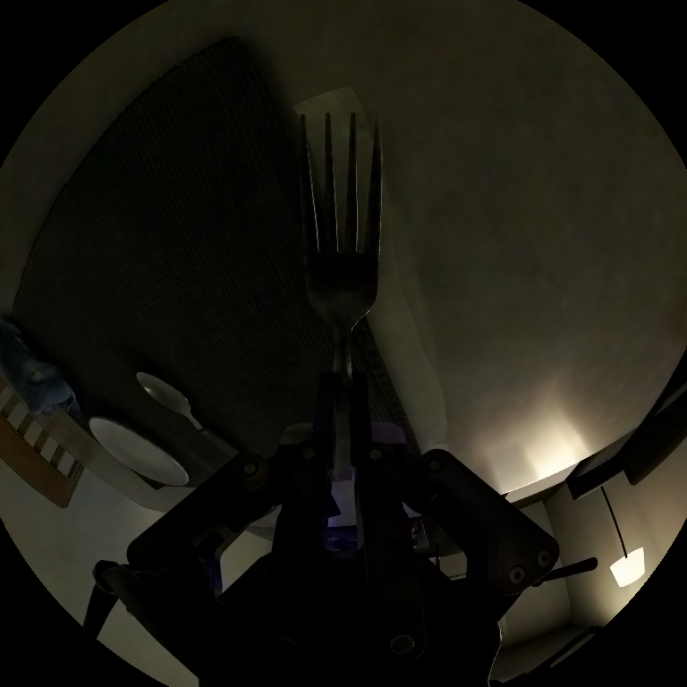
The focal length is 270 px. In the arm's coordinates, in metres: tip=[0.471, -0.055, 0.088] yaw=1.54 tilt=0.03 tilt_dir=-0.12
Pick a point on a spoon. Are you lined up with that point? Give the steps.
Spoon: pixel (168, 394)
Where the gripper would land: (342, 349)
Offset right in the image ≈ -0.133 m
Offset up in the image ≈ -0.045 m
Image right, in the arm's axes = (cos(yaw), sin(yaw)) = (cos(1.54), sin(1.54)) = (0.031, 1.000)
Image up, in the arm's axes = (-sin(yaw), cos(yaw)) = (-1.000, 0.031)
Move = offset right × image right + offset up × image up = -0.133 × (0.031, 1.000) + (-0.045) × (-1.000, 0.031) = (0.041, -0.134) m
Goal = tip + move = (0.471, -0.055) + (0.041, -0.134) = (0.512, -0.189) m
Length of the move = √(0.041² + (-0.134)²) = 0.140 m
Lined up (within 0.02 m)? 0.140 ≥ 0.02, so no
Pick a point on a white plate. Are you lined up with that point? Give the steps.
White plate: pixel (136, 445)
Where the gripper would land: (342, 349)
Offset right in the image ≈ -0.242 m
Offset up in the image ≈ -0.145 m
Image right, in the arm's axes = (cos(yaw), sin(yaw)) = (cos(1.54), sin(1.54)) = (0.031, 1.000)
Image up, in the arm's axes = (-sin(yaw), cos(yaw)) = (-1.000, 0.031)
Move = offset right × image right + offset up × image up = -0.242 × (0.031, 1.000) + (-0.145) × (-1.000, 0.031) = (0.137, -0.246) m
Goal = tip + move = (0.471, -0.055) + (0.137, -0.246) = (0.608, -0.301) m
Length of the move = √(0.137² + (-0.246)²) = 0.282 m
Lined up (within 0.02 m)? 0.282 ≥ 0.02, so no
